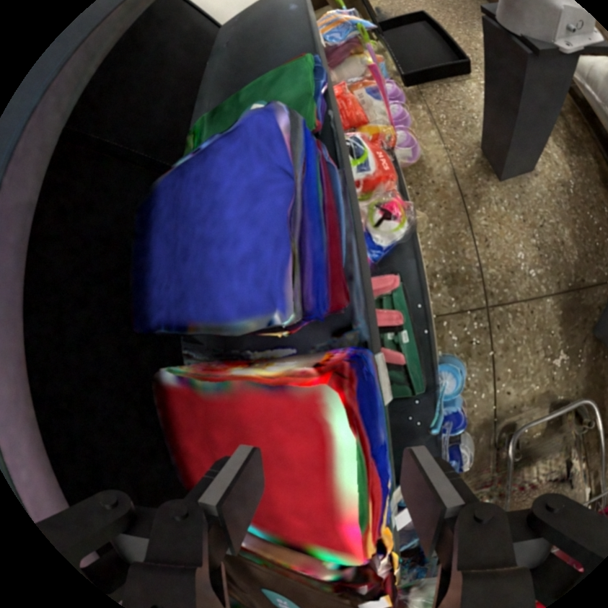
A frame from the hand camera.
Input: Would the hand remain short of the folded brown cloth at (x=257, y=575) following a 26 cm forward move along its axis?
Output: No
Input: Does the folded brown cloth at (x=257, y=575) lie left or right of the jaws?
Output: left
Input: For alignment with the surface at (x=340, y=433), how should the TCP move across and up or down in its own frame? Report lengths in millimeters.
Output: 5 to the right and 40 down
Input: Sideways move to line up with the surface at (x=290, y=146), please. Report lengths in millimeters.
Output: 37 to the left
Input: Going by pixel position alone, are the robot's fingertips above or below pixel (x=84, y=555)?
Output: Above
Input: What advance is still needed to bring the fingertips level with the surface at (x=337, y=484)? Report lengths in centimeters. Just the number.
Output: 11.5
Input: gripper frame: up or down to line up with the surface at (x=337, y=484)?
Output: down
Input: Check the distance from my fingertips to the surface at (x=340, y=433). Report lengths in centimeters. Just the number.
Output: 12.0
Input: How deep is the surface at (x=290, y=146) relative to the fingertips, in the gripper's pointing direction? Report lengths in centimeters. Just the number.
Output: 10.9
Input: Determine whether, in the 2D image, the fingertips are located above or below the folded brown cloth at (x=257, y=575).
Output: Above
